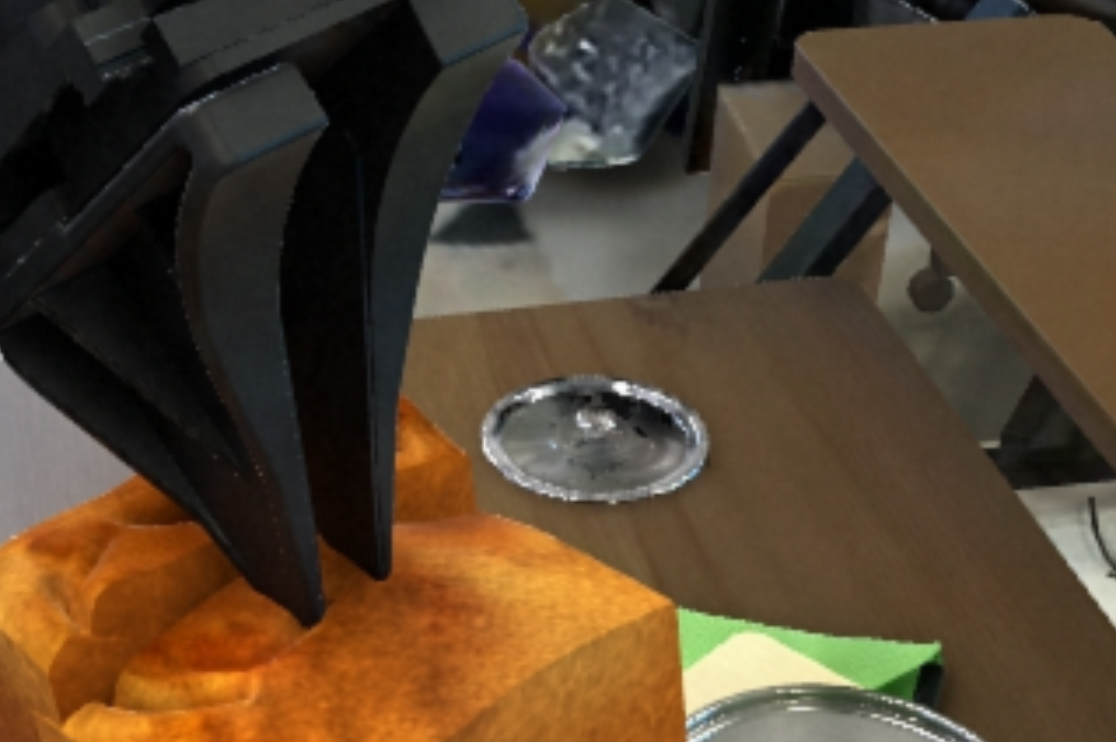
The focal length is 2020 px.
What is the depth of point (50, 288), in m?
0.34
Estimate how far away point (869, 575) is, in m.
0.80
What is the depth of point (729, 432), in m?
0.88
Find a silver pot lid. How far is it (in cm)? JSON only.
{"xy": [571, 442], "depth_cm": 86.5}
